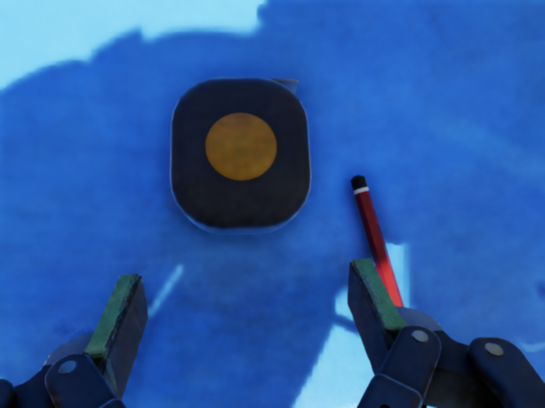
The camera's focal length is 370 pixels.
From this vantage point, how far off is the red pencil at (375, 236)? About 17.7 centimeters.
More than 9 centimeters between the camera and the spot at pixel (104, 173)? yes
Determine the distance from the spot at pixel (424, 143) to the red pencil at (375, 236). I'd say 5.9 centimeters.
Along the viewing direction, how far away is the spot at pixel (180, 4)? Somewhere near 19.8 centimeters.
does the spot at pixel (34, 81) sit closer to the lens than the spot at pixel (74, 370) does no
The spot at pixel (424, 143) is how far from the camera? About 19.2 centimeters.
